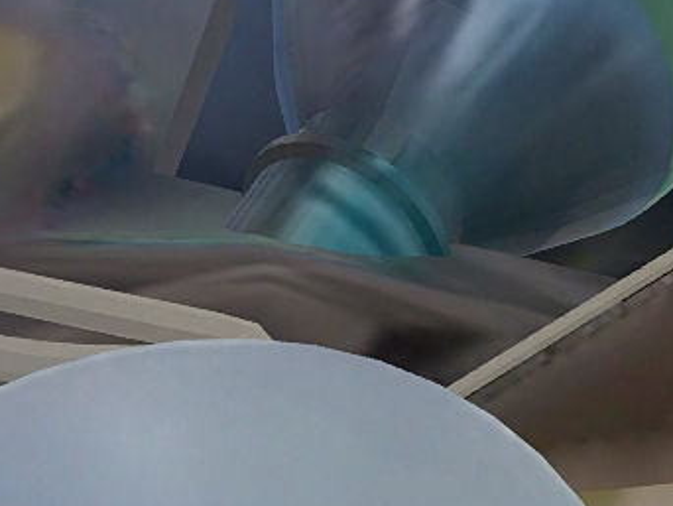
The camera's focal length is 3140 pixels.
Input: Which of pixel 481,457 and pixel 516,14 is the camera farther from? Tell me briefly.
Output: My answer is pixel 516,14.
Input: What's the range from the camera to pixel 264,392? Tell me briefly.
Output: Roughly 27.8 cm from the viewpoint.
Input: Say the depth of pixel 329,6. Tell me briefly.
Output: Its depth is about 46.2 cm.
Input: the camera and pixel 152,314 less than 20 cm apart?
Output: nope
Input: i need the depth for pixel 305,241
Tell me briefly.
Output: Depth: 43.9 cm.
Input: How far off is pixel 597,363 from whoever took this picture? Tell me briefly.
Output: The depth is 37.9 cm.
